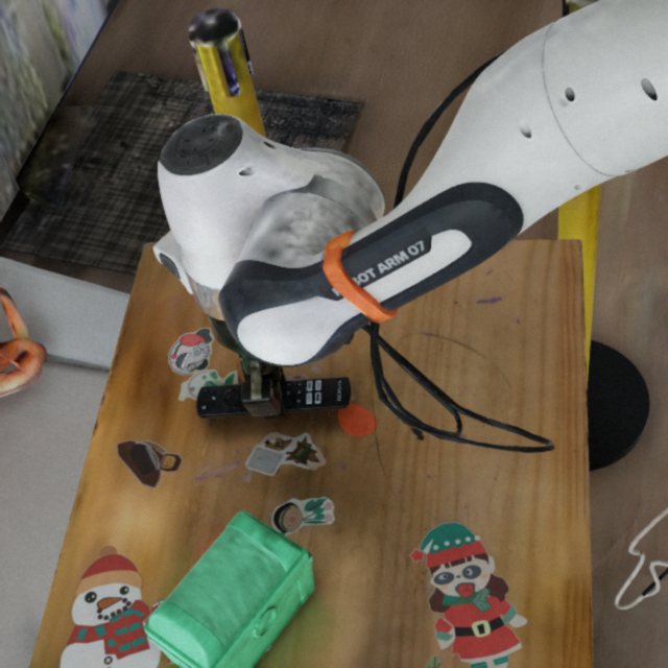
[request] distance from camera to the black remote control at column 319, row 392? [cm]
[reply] 116 cm
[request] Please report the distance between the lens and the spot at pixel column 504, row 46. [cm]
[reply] 293 cm
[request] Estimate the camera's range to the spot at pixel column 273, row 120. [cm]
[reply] 286 cm
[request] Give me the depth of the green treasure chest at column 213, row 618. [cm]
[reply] 95 cm
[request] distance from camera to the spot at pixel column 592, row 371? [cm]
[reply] 225 cm
